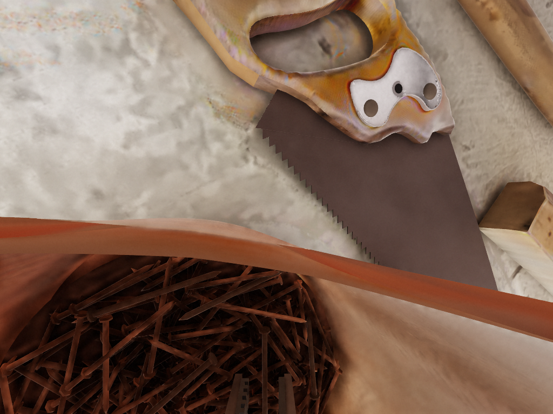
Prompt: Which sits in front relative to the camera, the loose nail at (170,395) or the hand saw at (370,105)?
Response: The loose nail

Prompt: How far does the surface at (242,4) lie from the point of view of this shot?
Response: About 12.8 centimetres

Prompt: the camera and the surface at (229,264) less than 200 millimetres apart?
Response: Yep

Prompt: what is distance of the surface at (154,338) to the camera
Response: About 11.9 centimetres

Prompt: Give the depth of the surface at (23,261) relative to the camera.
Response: About 8.3 centimetres

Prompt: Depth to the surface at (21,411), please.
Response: About 11.1 centimetres

